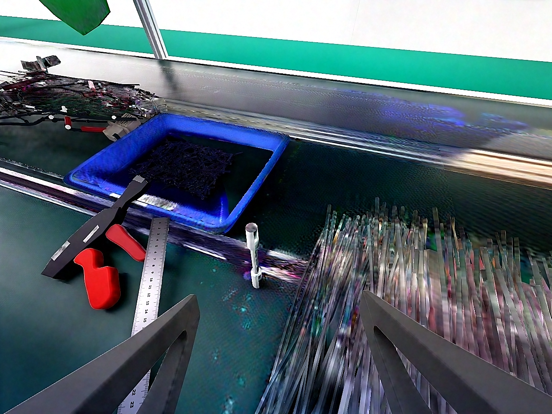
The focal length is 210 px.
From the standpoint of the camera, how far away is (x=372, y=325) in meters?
0.089

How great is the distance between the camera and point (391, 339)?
0.074 metres

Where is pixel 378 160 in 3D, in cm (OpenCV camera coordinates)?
(24.5, -11.0, 49.6)

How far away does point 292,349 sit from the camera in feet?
0.805

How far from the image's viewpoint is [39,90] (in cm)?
59.6

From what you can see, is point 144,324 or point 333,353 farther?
point 144,324

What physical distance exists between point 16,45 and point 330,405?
199.7 cm

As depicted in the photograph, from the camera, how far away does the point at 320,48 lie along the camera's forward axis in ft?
3.391

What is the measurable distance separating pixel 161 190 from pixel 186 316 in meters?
0.401

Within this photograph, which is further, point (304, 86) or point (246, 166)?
point (304, 86)

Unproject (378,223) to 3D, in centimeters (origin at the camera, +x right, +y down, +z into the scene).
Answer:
(15.2, 2.5, 30.8)

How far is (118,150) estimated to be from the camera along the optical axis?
1.551 feet

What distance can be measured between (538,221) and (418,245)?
1.039 ft

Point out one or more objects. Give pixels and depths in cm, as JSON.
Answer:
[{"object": "steel ruler", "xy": [142, 312], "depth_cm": 26.7}]

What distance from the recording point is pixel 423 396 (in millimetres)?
179

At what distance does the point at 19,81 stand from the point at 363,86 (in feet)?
3.571

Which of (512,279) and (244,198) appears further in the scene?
(244,198)

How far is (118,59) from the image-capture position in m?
0.962
